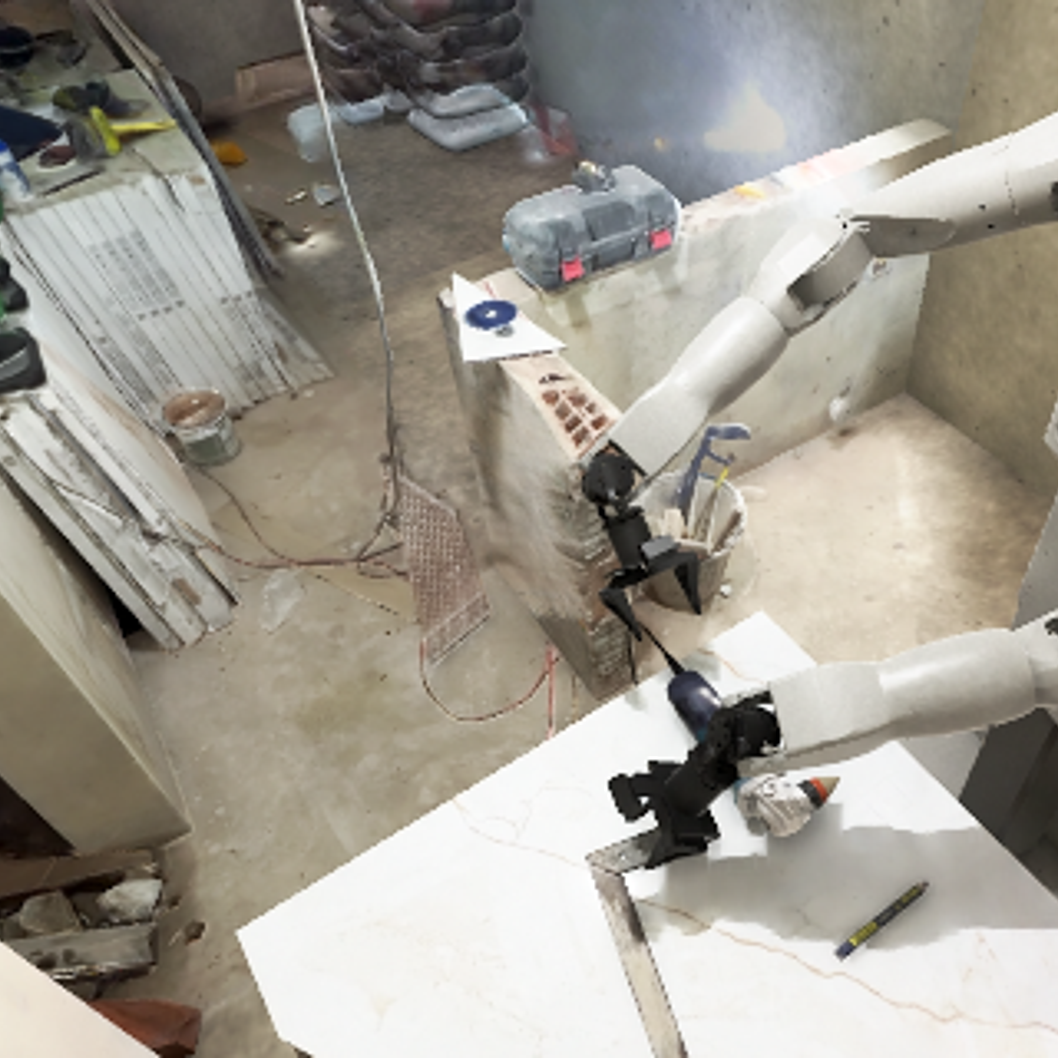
What's the actual width of the grey toolbox at (553, 226)? Answer in a sentence. Edge to edge, the grey toolbox at (553, 226) spans 24 cm.
I'm curious how long the grey toolbox at (553, 226) is. Answer in a sentence. The span of the grey toolbox at (553, 226) along its longest direction is 37 cm.
Give me the depth of the grey toolbox at (553, 226). Answer in a sentence. The distance between the lens and the grey toolbox at (553, 226) is 200 cm.
